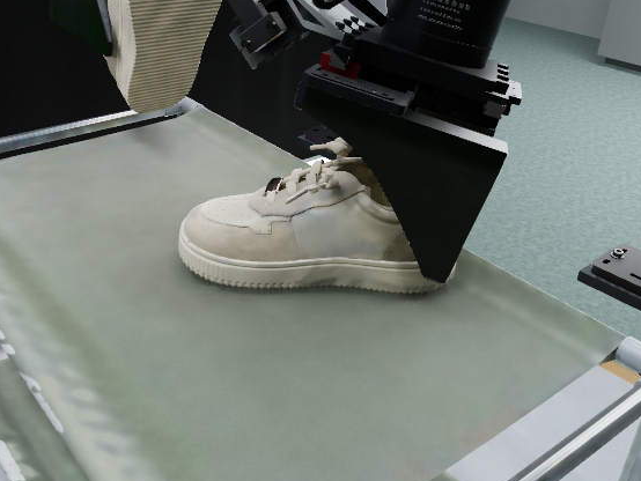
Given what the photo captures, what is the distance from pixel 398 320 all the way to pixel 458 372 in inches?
1.91

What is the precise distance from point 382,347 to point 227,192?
0.198 m

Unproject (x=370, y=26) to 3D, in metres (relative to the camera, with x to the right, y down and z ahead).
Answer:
(0.028, -0.121, 0.408)

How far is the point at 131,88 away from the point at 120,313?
21.7 cm

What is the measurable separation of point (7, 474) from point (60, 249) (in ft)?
0.624

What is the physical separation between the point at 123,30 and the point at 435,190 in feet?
0.928

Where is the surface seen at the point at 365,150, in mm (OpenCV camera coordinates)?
(21, -43, 342)

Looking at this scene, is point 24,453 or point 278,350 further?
point 24,453

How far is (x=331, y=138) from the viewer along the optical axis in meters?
1.036

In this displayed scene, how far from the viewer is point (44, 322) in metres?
0.369

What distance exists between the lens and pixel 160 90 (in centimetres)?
55.1

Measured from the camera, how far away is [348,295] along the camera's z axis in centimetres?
40.9

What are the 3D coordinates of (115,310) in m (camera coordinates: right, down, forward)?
(-0.113, 0.038, 0.384)

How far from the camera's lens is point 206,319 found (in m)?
0.382

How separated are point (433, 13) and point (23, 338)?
258mm

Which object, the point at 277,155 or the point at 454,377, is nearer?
the point at 454,377

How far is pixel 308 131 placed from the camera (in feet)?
3.451

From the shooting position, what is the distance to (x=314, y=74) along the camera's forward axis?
1.106 ft

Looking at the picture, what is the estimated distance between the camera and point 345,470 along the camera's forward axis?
0.297 m

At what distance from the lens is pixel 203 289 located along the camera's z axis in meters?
0.407

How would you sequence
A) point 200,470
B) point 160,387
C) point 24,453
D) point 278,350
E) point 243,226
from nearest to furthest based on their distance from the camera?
point 200,470 → point 160,387 → point 278,350 → point 243,226 → point 24,453

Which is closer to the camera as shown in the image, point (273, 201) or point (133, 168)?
point (273, 201)

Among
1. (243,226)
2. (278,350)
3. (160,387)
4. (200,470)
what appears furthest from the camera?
(243,226)
